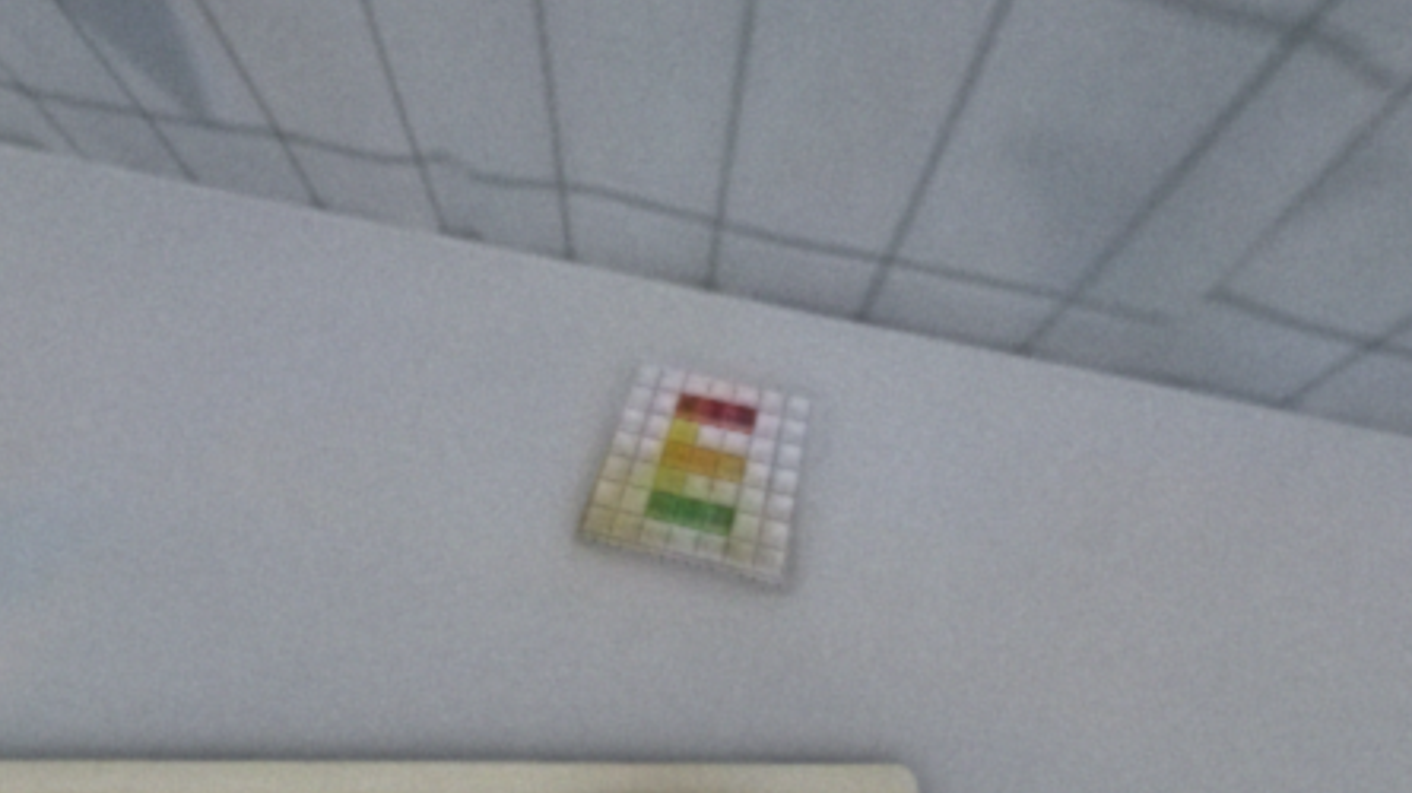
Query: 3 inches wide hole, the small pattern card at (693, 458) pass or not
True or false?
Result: True
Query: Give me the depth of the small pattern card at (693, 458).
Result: ~16.6 centimeters
